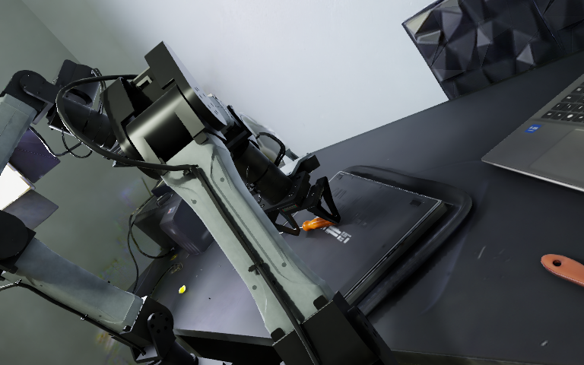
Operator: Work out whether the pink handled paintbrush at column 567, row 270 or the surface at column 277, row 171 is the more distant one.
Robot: The surface at column 277, row 171 is farther.
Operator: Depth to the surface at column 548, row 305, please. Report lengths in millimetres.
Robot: The surface at column 548, row 305 sits about 443 mm away.
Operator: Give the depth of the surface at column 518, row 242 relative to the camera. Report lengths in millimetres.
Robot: It's about 531 mm away.
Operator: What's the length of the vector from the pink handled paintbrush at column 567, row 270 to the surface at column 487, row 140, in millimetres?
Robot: 341 mm
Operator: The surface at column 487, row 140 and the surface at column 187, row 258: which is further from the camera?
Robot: My answer is the surface at column 187, row 258.
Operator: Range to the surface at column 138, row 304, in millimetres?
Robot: Close to 725 mm.
